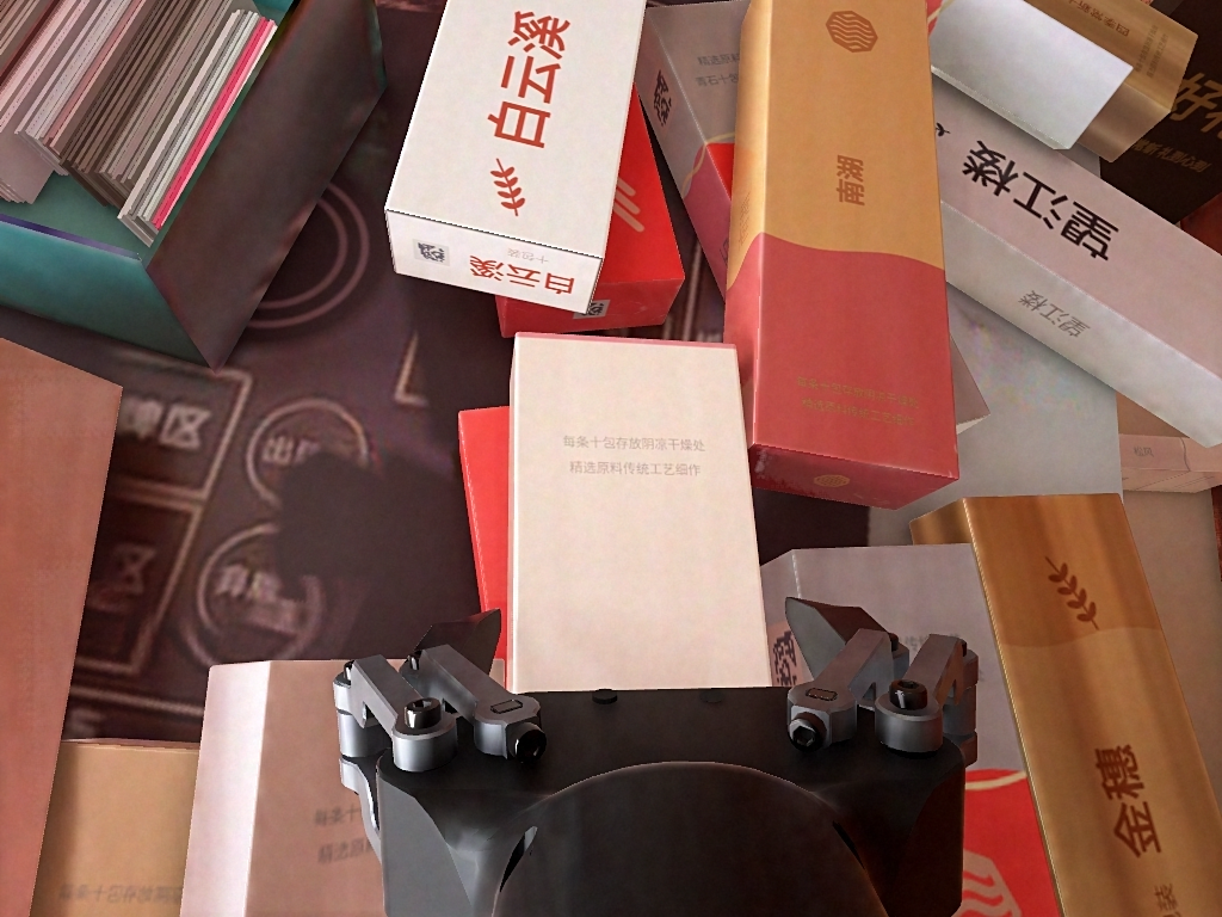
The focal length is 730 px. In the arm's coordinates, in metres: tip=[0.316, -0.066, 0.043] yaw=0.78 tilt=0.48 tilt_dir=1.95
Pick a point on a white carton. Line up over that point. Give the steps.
White carton: pixel (514, 79)
Going straight down, the gripper lands at: (628, 615)
Error right in the picture ≈ -0.042 m
Error up in the picture ≈ 0.235 m
Picture right, in the arm's axes = (cos(yaw), sin(yaw)) = (cos(0.78), sin(0.78)) = (0.711, 0.703)
Picture up, in the arm's axes = (-sin(yaw), cos(yaw)) = (-0.703, 0.711)
Move = error right × picture right + error up × picture up = -0.042 × (0.711, 0.703) + 0.235 × (-0.703, 0.711) = (-0.195, 0.138) m
Goal = tip + move = (0.316, -0.066) + (-0.195, 0.138) = (0.121, 0.072) m
Distance to move = √((-0.195)² + 0.138²) = 0.239 m
Lined up to begin with (within 0.02 m)? 0.239 ≥ 0.02, so no
